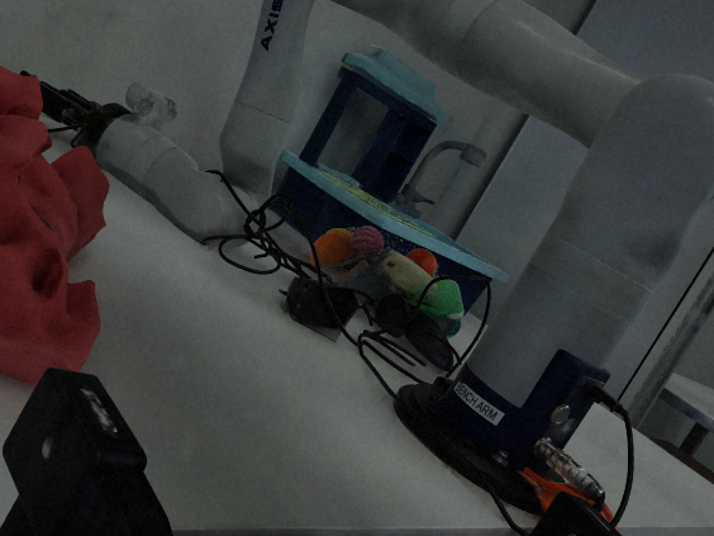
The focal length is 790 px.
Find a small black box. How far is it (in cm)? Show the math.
Pixel: (306, 302)
Endpoints: (292, 319), (327, 304)
Span in the image = √((327 − 292)² + (319 − 304)²) = 38 px
True span ≈ 3.7 cm
Distance from the camera = focal length × true span ÷ span in the image = 790 × 3.7 ÷ 38 = 76.9 cm
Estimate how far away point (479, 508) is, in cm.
55.2
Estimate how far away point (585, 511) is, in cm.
32.4
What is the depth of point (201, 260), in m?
0.788
